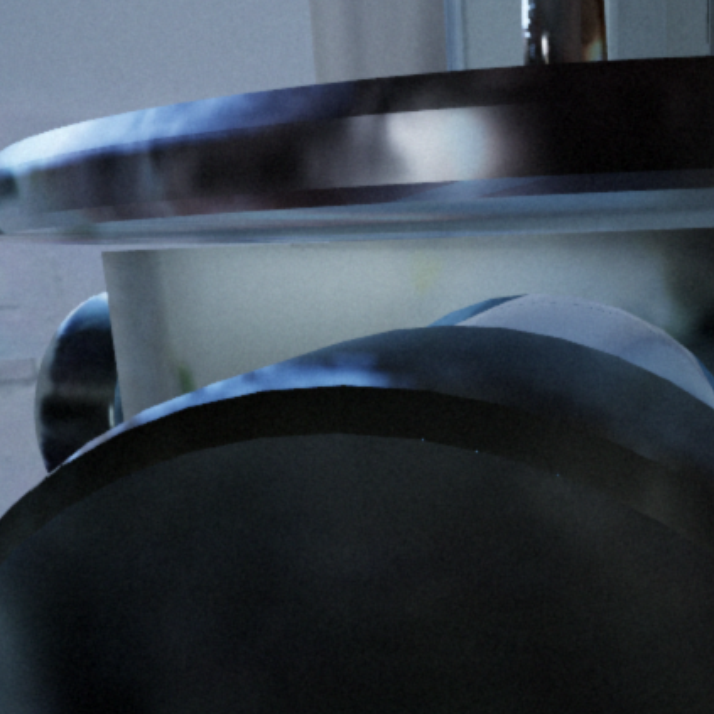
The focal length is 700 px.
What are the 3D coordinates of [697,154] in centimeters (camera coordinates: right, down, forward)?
(1.9, -1.2, 3.7)

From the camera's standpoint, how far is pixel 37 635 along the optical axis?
30mm

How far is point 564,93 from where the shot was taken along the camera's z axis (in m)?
0.039

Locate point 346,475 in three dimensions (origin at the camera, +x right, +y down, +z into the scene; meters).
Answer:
(0.000, 0.004, 0.024)

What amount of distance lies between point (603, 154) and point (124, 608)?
0.032 m

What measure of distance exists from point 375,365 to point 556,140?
0.021 m

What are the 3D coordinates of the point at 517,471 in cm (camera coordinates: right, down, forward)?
(0.5, 0.4, 2.2)

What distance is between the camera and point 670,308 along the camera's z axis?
63 mm

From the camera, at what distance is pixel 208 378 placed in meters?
0.083

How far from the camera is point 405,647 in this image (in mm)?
25

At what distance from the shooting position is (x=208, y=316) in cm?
8.1

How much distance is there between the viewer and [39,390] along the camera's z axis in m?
0.134

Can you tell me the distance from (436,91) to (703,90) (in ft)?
0.050

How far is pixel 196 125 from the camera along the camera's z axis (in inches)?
1.96

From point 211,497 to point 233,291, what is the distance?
5.5 centimetres

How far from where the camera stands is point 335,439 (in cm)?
2.4
